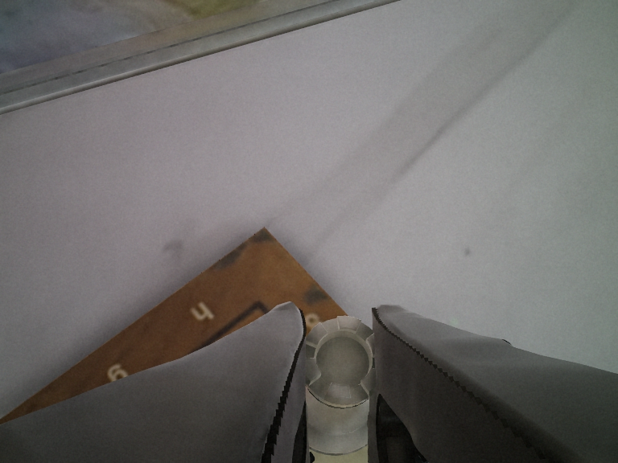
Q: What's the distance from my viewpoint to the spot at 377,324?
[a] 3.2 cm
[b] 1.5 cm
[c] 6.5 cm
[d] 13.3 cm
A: c
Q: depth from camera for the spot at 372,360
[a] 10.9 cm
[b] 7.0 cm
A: b
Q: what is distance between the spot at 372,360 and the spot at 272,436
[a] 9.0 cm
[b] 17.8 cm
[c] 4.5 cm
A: c
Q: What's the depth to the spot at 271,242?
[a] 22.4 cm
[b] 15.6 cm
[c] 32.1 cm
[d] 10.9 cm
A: b
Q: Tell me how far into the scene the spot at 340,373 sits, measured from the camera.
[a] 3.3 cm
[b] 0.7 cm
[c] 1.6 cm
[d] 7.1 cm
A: d
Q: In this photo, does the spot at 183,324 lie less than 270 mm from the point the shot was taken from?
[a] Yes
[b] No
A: a
